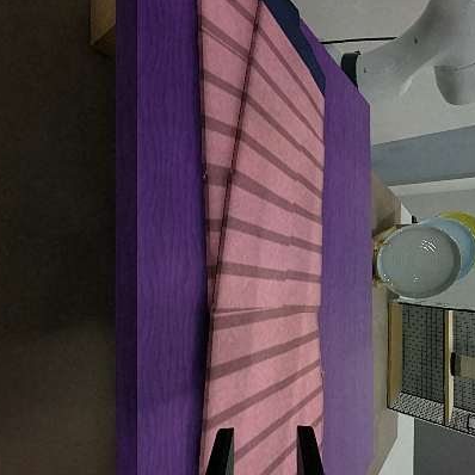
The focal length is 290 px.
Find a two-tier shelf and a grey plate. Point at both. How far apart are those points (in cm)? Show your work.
Two-tier shelf: pixel (468, 409), depth ~ 86.1 cm
Grey plate: pixel (426, 248), depth ~ 69.2 cm
Difference in the image plane ~ 53.6 cm
Depth difference = 86.1 - 69.2 = 16.9 cm
Total distance = sqrt(difference in the image plane**2 + depth difference**2) = sqrt(53.6**2 + 16.9**2) = 56.2 cm
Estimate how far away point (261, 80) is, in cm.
19.3
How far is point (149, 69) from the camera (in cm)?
13.6
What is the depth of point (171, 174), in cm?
14.5
